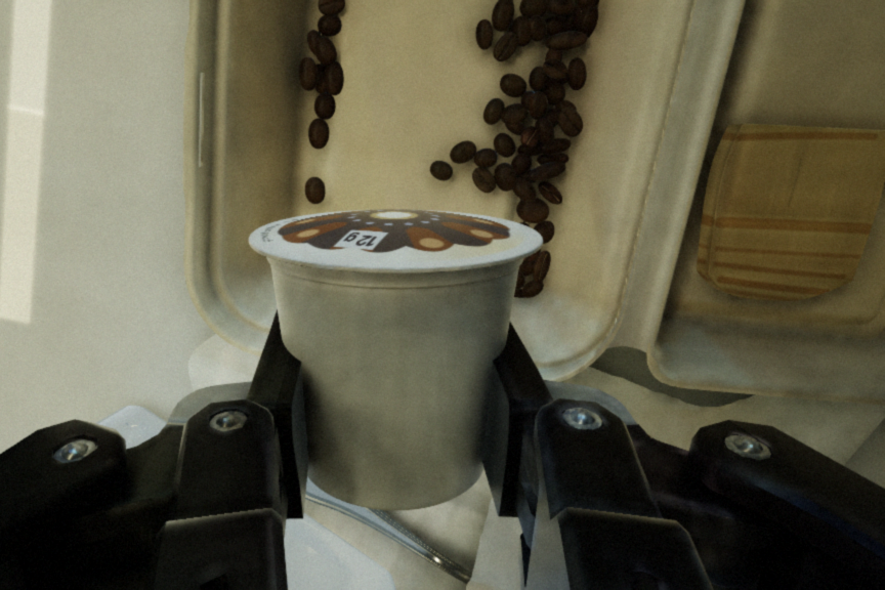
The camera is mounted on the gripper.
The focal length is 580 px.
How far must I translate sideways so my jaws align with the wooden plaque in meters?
right 0.159m
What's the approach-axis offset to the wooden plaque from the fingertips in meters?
about 0.108m
